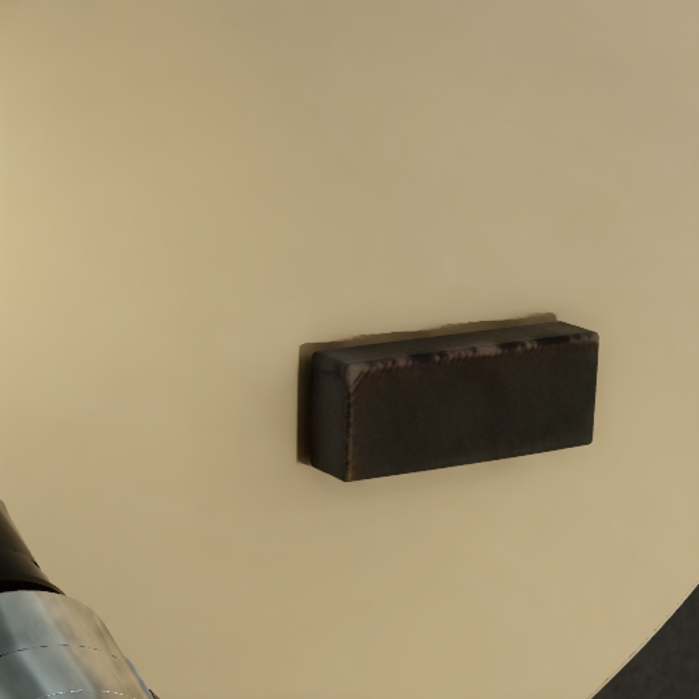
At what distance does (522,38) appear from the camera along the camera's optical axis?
1.009 metres

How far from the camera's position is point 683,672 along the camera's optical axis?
8.635ft

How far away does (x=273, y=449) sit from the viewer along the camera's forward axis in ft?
3.233

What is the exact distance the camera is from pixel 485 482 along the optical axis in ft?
3.428

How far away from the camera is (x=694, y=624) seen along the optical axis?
262.6 cm

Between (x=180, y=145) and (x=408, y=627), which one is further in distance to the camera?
(x=408, y=627)

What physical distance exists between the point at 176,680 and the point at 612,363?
239 mm

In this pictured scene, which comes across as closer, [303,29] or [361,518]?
[303,29]

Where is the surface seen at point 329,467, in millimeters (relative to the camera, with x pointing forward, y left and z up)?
(981, 8, -47)

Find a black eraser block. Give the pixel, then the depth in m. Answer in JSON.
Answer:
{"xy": [355, 389], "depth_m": 0.966}

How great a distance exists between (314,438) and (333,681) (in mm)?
109

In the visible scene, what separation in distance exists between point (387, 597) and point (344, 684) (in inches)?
1.60

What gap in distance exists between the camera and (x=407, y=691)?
1046 millimetres

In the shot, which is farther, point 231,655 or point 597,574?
point 597,574

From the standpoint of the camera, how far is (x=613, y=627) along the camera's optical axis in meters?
1.100

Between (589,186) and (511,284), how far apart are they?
0.055 meters

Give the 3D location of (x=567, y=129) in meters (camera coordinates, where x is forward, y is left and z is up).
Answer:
(1.030, -0.092, 0.093)

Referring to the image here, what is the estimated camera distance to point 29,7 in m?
0.891
